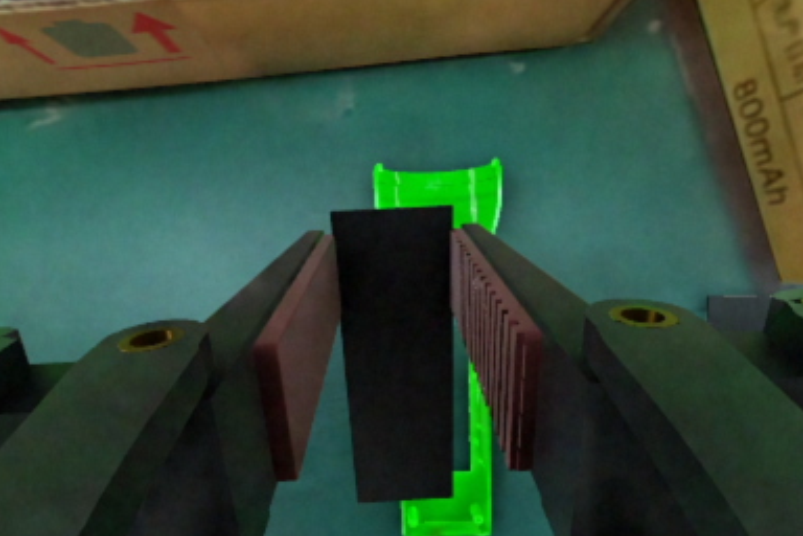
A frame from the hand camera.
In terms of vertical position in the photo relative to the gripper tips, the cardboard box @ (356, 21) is further up.
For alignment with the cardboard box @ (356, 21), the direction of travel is left.
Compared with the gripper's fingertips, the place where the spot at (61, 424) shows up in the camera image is lower.
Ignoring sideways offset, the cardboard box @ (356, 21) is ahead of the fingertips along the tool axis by 8 cm.
